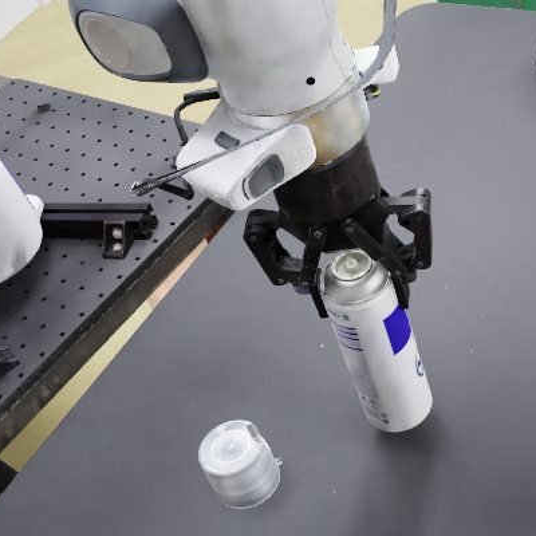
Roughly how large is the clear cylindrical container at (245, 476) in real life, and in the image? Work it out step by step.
True span ~ 7.6 cm
Edges: (219, 425), (262, 501)
Span in pixels = sqrt((262 - 219)**2 + (501 - 425)**2) = 87 px
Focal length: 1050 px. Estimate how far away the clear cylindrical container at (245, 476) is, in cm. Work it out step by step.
Distance = focal length * true span / span in pixels = 1050 * 7.6 / 87 = 91.7 cm
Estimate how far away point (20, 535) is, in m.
0.94
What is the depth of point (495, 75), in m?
1.29
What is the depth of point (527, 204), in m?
1.11
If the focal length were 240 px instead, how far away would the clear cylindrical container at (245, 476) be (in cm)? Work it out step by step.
Distance = focal length * true span / span in pixels = 240 * 7.6 / 87 = 21.0 cm
